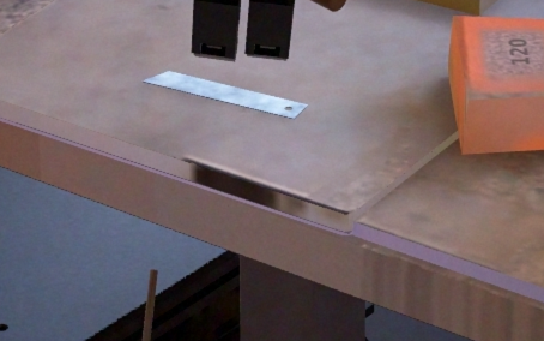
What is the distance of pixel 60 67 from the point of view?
177.9 cm

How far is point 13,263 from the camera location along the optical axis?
91.82 inches

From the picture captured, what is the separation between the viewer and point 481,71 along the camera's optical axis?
66.80 inches

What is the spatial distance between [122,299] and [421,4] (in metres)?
0.525

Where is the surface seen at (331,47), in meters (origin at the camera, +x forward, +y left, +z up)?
(1.799, -0.035, 0.073)

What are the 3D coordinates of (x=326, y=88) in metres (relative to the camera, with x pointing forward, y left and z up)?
(1.755, -0.032, 0.048)

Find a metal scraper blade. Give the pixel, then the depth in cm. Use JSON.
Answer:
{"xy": [210, 87], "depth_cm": 175.4}

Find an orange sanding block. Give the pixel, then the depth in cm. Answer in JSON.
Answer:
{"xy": [491, 53], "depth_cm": 171.4}

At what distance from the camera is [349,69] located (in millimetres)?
1775

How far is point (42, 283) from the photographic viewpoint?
2.306 m

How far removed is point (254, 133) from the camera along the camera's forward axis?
1.708m

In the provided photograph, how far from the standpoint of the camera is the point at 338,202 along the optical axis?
1642 millimetres

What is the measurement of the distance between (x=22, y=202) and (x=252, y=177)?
770 millimetres

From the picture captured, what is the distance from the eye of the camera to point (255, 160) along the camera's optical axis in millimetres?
1682

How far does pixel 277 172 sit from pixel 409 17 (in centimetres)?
20.3

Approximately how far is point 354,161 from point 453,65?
10.0cm

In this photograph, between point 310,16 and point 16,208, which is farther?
point 16,208
